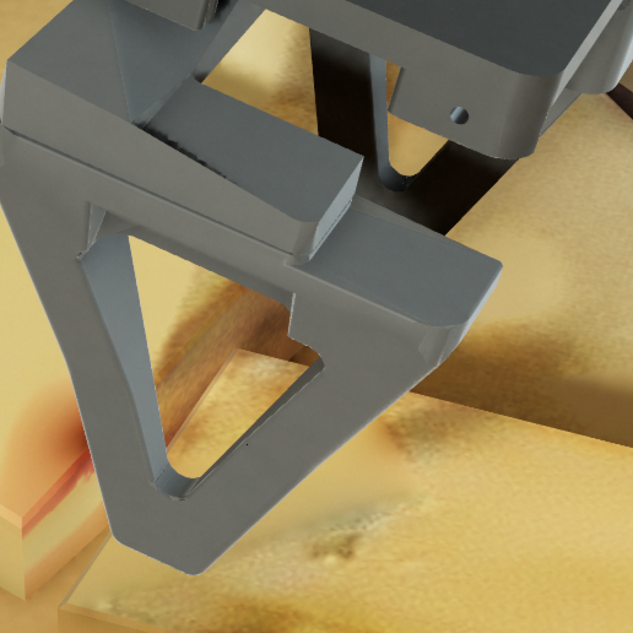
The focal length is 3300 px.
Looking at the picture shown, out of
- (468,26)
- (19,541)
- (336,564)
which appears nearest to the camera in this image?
(468,26)

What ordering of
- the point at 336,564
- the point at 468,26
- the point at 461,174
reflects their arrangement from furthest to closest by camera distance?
the point at 336,564
the point at 461,174
the point at 468,26

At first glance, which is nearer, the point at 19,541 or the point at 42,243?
the point at 42,243

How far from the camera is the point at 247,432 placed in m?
0.461

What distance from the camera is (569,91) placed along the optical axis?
1.724ft

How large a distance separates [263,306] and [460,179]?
6.07 inches

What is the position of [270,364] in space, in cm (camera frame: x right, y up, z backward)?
(-0.9, -0.9, -64.0)

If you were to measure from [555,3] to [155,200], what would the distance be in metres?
0.058

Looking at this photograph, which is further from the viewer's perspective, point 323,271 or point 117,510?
point 117,510

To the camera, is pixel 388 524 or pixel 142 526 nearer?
pixel 142 526

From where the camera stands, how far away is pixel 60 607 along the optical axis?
0.588 m

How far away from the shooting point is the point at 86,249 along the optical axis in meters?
0.435

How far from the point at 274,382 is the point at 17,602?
68 millimetres

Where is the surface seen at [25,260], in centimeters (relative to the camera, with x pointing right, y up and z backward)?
(-3.9, 0.8, -44.3)

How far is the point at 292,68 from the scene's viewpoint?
76.9 centimetres

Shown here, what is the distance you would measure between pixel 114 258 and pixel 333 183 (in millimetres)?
39

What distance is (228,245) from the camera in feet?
1.382

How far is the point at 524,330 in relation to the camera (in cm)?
71.8

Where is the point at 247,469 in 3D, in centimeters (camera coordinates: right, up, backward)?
(-1.0, -2.1, -45.8)

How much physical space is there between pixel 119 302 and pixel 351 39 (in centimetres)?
5.6

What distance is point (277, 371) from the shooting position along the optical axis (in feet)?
2.096

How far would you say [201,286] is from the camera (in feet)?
2.224
